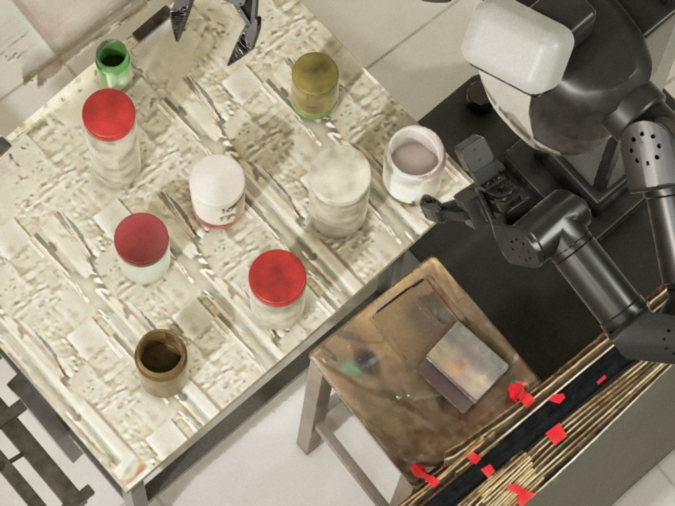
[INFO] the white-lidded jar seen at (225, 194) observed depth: 14.8 feet
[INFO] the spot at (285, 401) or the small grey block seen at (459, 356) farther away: The spot at (285, 401)
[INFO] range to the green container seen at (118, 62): 15.2 feet
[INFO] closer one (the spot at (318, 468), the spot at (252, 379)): The spot at (252, 379)
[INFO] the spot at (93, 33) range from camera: 18.2 feet
